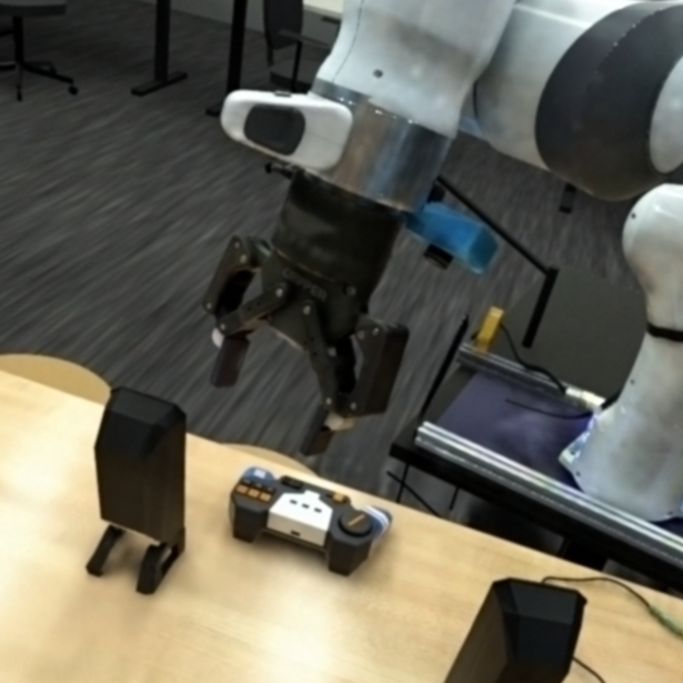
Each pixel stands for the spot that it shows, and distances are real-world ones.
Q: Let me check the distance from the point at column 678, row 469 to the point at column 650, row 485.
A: 38 millimetres
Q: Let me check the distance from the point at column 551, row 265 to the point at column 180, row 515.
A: 875 millimetres
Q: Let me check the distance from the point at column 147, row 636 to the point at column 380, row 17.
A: 473 millimetres
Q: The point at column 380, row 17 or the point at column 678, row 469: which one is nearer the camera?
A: the point at column 380, row 17
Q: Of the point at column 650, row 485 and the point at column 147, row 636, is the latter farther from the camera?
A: no
